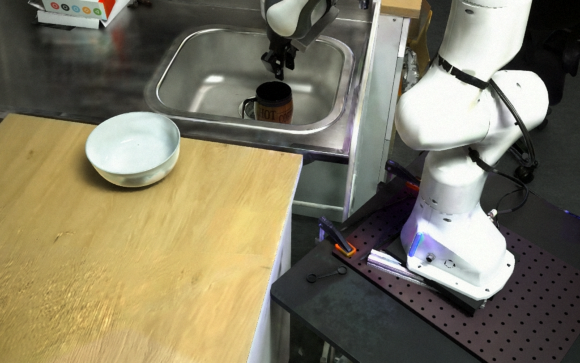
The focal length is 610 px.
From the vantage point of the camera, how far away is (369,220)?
130.9cm

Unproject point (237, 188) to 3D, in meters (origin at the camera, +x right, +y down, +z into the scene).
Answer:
(-0.101, 0.012, 1.163)

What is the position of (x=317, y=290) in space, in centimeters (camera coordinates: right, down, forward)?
(5.4, 21.3, 119.6)

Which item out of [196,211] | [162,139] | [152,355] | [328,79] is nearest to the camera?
[152,355]

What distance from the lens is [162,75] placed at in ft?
4.67

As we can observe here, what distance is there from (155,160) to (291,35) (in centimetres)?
36.0

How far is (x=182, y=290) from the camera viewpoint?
996mm

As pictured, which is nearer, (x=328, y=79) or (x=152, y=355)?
(x=152, y=355)

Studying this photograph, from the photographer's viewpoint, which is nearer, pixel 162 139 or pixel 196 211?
pixel 196 211

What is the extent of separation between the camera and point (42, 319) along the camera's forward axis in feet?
3.14

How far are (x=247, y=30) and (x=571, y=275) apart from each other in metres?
0.95

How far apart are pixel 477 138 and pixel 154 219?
57.7 centimetres

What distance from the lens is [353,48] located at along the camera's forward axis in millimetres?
1519

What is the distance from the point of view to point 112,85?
1.40 metres

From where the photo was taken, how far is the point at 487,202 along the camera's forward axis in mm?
1365

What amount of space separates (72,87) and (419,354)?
949 millimetres

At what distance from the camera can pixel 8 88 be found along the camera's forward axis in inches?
54.67
